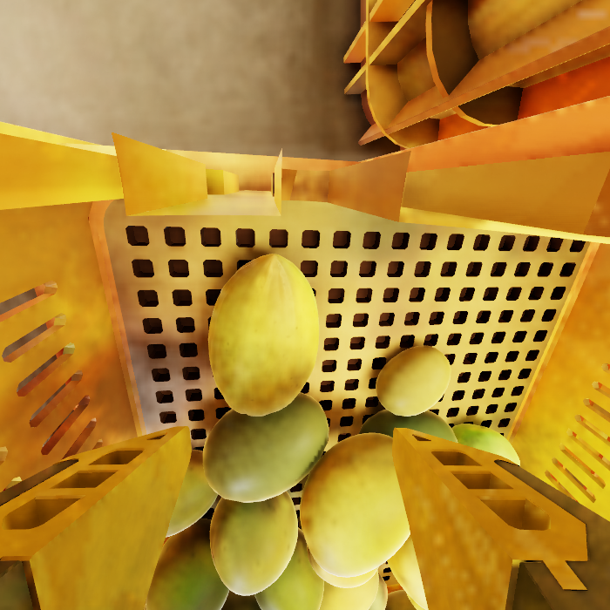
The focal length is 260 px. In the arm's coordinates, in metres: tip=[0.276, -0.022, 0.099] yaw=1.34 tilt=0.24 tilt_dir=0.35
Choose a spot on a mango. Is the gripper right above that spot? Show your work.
Mango: at (275, 322)
Spot straight below the gripper: (287, 392)
Offset right in the image ≈ -0.004 m
Offset up in the image ≈ 0.040 m
Image right, in the arm's axes = (cos(yaw), sin(yaw)) = (cos(1.34), sin(1.34)) = (0.229, 0.973)
Image up, in the arm's axes = (-sin(yaw), cos(yaw)) = (-0.973, 0.229)
Move = offset right · image right + offset up · image up = -0.004 · (0.229, 0.973) + 0.040 · (-0.973, 0.229) = (-0.040, 0.005) m
Goal = tip + move = (0.276, -0.022) + (-0.040, 0.005) = (0.236, -0.017) m
Distance to move = √((-0.040)² + 0.005²) = 0.040 m
Lined up (within 0.02 m)? 0.040 ≥ 0.02, so no
